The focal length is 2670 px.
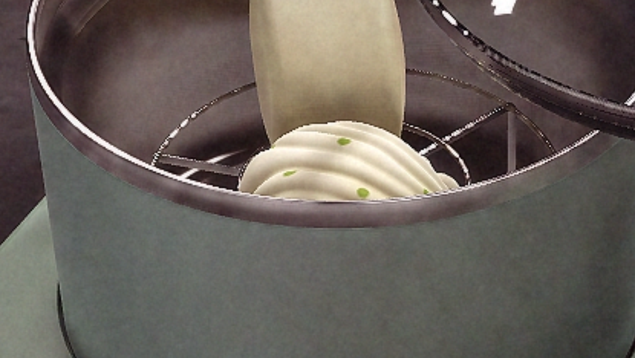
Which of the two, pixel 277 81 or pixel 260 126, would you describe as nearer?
pixel 277 81

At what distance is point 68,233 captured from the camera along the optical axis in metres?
0.652

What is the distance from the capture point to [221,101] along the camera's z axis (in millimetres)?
720

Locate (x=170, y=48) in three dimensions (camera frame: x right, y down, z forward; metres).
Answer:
(-0.040, -0.036, 0.726)

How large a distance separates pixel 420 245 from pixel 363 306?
21 mm

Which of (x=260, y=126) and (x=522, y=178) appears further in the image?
(x=260, y=126)

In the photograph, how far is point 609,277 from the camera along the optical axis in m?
0.649

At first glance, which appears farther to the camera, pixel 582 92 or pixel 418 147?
pixel 418 147

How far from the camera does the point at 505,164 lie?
746mm

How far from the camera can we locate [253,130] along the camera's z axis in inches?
29.78

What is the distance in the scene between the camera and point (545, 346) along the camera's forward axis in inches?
25.21

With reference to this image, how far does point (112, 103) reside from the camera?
0.713 meters

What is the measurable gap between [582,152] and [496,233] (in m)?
0.027

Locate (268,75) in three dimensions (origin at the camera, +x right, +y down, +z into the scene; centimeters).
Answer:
(-1.2, -2.6, 68.0)

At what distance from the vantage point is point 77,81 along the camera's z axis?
2.253 feet

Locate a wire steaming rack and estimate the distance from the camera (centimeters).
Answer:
(511, 139), 72.5 centimeters

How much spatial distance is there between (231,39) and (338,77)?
2.77 inches

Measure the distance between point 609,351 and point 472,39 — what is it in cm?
13.3
